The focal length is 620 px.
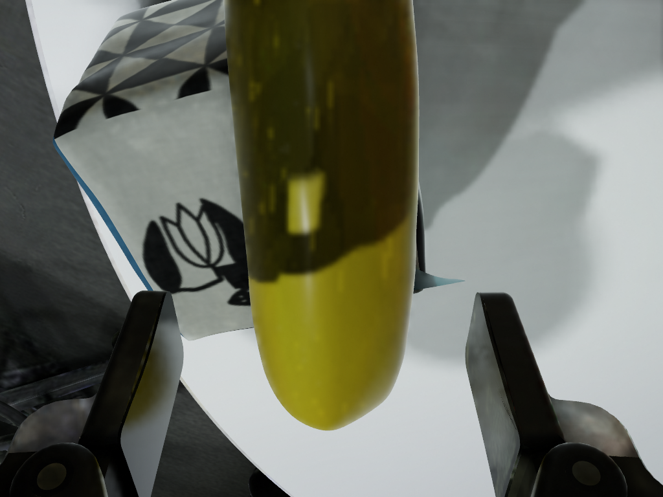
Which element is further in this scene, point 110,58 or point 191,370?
point 191,370

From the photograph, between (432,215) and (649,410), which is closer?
(432,215)

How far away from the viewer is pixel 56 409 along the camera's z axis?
0.343 ft

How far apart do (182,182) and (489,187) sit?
0.140m

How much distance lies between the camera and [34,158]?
1093mm

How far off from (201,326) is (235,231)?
0.037m

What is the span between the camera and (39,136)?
106.6 cm

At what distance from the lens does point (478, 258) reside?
0.273 meters

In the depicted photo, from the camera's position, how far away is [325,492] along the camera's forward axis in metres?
0.395

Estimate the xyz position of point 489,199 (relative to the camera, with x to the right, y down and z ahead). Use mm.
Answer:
(65, -20, 254)

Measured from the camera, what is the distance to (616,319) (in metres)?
0.296

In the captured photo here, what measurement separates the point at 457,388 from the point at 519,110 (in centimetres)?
16.1

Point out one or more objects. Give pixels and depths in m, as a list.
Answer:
- yellow banana [311, 266]: 0.123 m

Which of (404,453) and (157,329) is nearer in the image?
(157,329)

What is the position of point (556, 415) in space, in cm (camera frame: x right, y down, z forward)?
(3.7, 2.7, 10.1)

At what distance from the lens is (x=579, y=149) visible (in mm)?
239

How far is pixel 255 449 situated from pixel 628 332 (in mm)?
216

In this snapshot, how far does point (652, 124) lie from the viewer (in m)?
0.232
